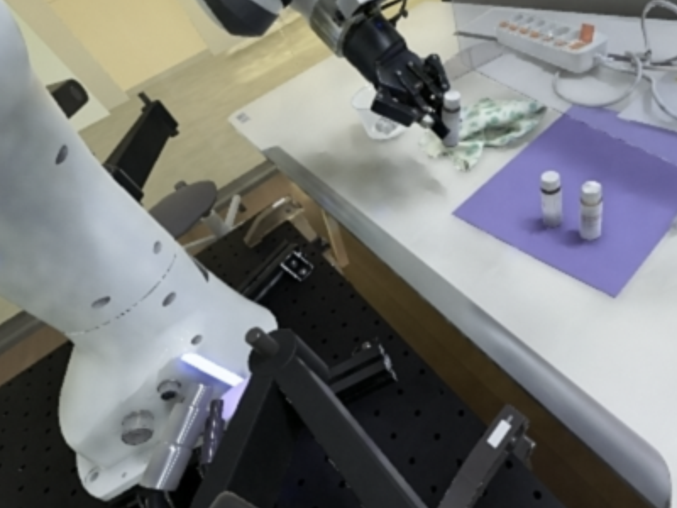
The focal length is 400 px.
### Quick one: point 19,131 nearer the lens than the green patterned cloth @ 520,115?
Yes.

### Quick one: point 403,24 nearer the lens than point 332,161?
No.

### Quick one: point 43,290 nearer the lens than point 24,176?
No.

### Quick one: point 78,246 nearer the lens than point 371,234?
Yes.

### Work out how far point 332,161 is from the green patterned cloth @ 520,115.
I'd say 14.8 inches.

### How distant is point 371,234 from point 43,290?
My estimate is 15.9 inches.

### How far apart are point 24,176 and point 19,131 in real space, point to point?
About 1.2 inches.

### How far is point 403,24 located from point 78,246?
They're about 47.5 inches apart.

